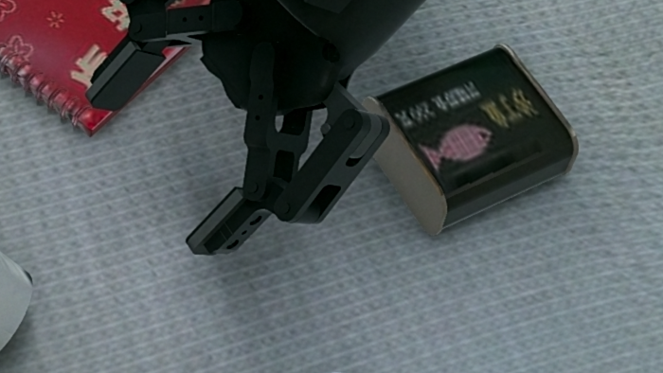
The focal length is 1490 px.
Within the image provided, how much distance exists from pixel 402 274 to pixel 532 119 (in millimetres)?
113

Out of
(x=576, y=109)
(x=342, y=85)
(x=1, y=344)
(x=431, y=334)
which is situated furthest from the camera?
(x=576, y=109)

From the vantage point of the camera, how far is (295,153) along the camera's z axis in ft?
2.189

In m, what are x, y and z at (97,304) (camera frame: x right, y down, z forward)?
(-0.120, 0.060, 0.776)

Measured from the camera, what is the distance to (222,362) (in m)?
0.766

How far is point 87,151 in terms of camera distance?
82.6 cm

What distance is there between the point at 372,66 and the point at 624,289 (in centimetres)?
19.8

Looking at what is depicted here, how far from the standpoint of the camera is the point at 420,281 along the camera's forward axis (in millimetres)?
805

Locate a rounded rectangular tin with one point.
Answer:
(502, 142)

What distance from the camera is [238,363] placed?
0.767 metres

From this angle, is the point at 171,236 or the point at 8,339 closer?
the point at 8,339

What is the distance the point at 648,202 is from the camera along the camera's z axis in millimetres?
851

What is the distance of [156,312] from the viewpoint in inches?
30.60

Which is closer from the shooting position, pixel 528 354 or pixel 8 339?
pixel 8 339

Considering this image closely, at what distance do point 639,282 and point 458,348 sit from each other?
11.4 cm

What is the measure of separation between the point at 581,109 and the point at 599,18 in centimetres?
7.4

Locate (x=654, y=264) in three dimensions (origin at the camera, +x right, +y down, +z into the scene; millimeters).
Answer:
(180, 44, 828)

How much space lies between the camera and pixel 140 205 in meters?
0.811
